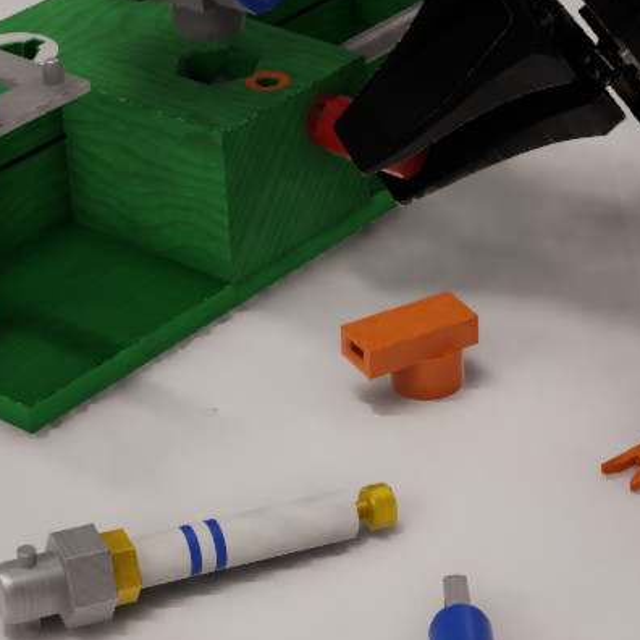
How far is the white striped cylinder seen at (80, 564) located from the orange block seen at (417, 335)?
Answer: 135 millimeters
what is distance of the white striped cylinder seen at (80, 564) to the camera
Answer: 598 millimeters
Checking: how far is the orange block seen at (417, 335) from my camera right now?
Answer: 683 millimeters
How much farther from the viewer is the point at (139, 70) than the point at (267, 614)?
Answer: 140 millimeters
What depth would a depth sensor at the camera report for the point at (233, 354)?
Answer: 722 millimeters
